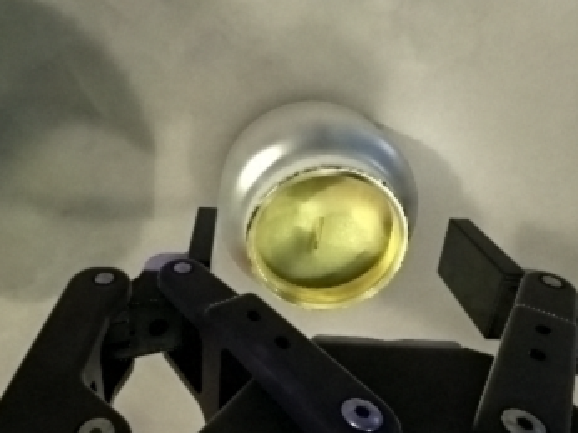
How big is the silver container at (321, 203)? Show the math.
Physical size ≈ 7.9 cm
Opposite edges: (234, 144), (400, 266)
Size in the image = √((400 − 234)² + (266 − 144)²) = 206 px
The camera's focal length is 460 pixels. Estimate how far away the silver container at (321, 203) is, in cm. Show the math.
Distance from the camera = focal length × physical size ÷ size in the image = 460 × 7.9 ÷ 206 = 17.6 cm
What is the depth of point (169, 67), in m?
0.202
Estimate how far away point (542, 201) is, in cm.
22.2
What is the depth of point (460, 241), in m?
0.147
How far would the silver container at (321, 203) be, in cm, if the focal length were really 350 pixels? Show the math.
Distance from the camera = focal length × physical size ÷ size in the image = 350 × 7.9 ÷ 206 = 13.4 cm
